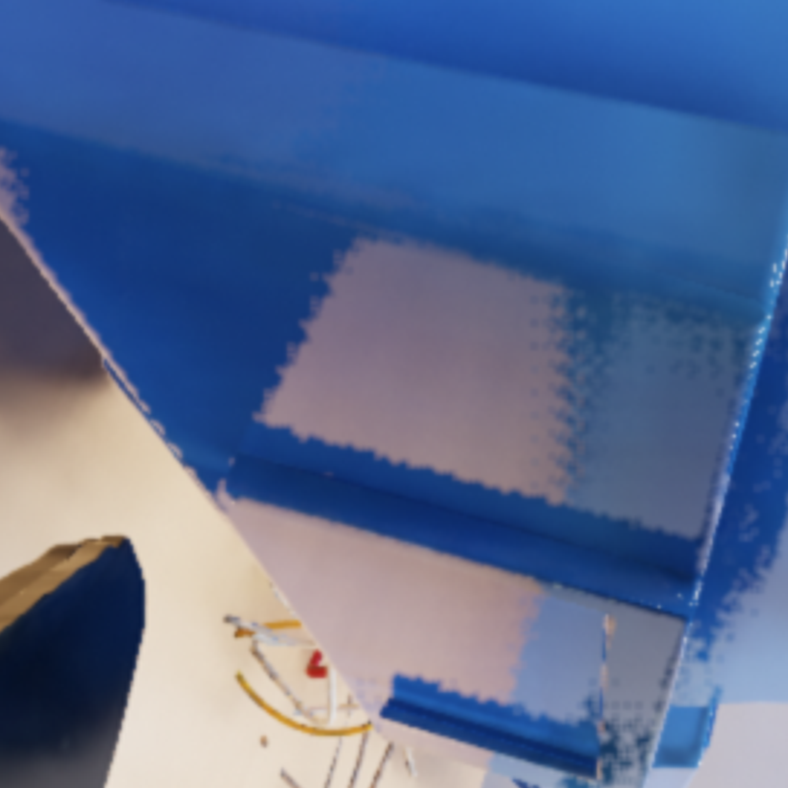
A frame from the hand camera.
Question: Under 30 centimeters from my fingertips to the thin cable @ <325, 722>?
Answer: Yes

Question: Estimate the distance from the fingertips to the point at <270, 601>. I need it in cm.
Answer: 20.5

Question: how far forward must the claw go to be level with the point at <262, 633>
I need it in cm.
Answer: 7.3

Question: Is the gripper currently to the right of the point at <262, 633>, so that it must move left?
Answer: Yes

